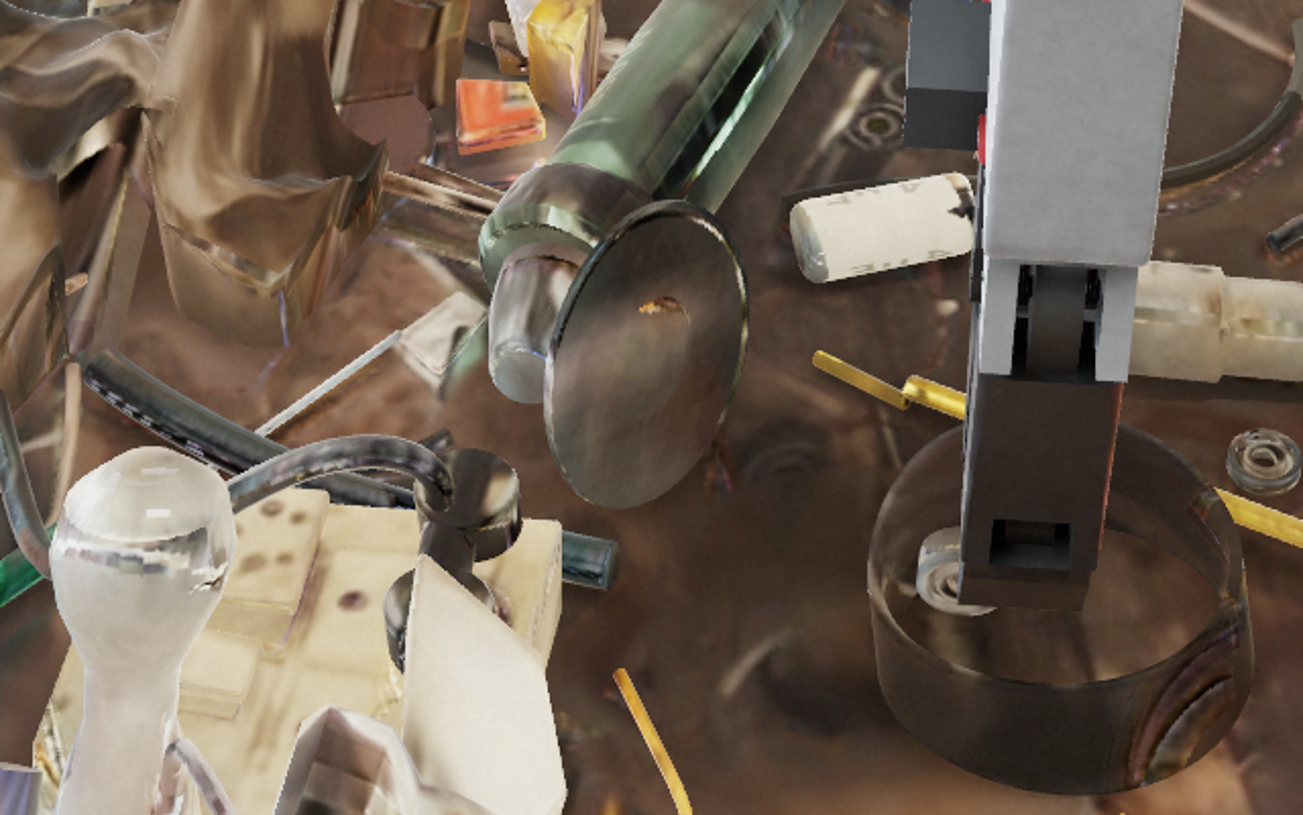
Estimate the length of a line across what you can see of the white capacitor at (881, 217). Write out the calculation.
True size: about 2.8 cm
Edge pixels: (876, 187), (892, 268)
Size in the image = sqrt((892 - 876)^2 + (268 - 187)^2) = 83 px
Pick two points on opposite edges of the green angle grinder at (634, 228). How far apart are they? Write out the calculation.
True size: about 8.4 cm
Edge pixels: (506, 193), (742, 259)
Size in the image = sqrt((742 - 506)^2 + (259 - 193)^2) = 245 px
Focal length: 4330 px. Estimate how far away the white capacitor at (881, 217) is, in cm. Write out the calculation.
Distance from the camera = focal length * true size / size in the image = 4330 * 2.8 / 83 = 146.1 cm
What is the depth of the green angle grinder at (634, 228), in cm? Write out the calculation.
Distance from the camera = focal length * true size / size in the image = 4330 * 8.4 / 245 = 148.5 cm
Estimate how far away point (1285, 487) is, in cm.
141.7
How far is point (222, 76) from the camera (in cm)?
149.2
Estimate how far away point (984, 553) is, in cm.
127.5
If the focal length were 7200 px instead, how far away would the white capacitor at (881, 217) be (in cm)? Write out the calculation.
Distance from the camera = focal length * true size / size in the image = 7200 * 2.8 / 83 = 242.9 cm
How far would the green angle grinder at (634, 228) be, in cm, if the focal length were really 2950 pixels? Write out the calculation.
Distance from the camera = focal length * true size / size in the image = 2950 * 8.4 / 245 = 101.1 cm
